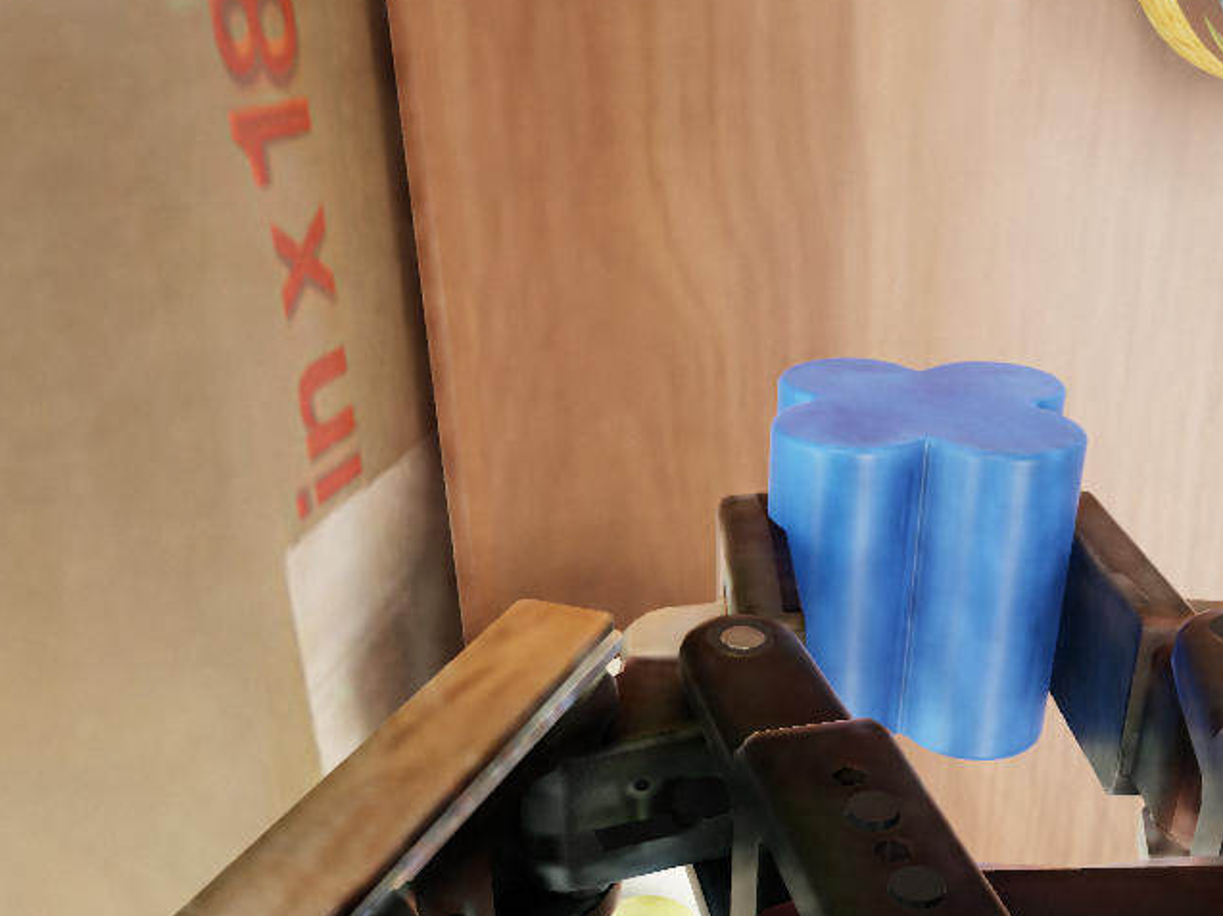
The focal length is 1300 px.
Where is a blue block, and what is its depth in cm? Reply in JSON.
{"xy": [914, 565], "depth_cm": 15.4}
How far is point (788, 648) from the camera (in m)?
0.122
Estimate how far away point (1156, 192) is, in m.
0.264
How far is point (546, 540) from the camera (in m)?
0.315
